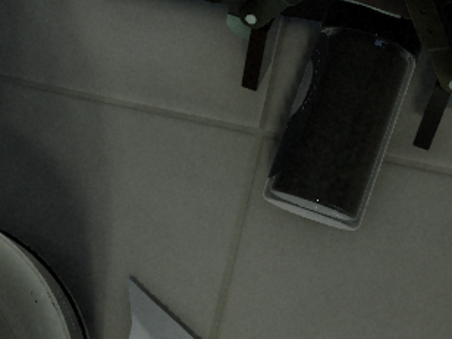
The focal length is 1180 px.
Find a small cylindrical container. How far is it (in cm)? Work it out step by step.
Location: (323, 173)
Edge pixels: (307, 218), (371, 35)
Size in the image = √((371 − 307)² + (218 − 35)²) = 194 px
Actual size ≈ 8.1 cm
Depth = focal length × actual size / size in the image = 1180 × 8.1 / 194 = 49.3 cm
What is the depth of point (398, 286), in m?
0.516
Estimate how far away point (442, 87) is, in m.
0.467
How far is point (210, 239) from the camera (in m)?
0.532
